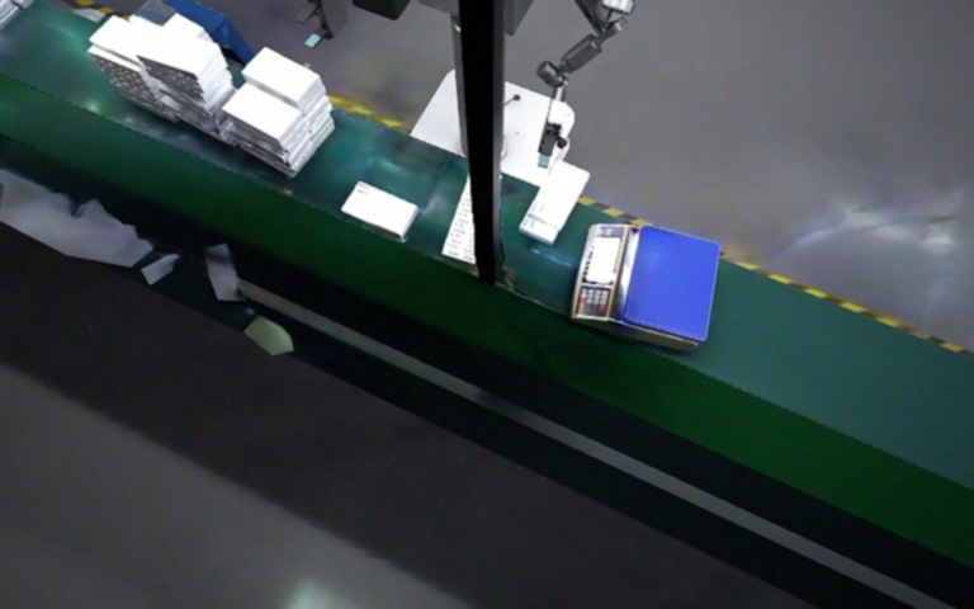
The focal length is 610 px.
**Question:** The blue scale platform width? Roughly is fine.
**Answer:** 0.2 m

**Question:** The pack @ column 551, row 194: how wide? Roughly is fine.
**Answer:** 0.1 m

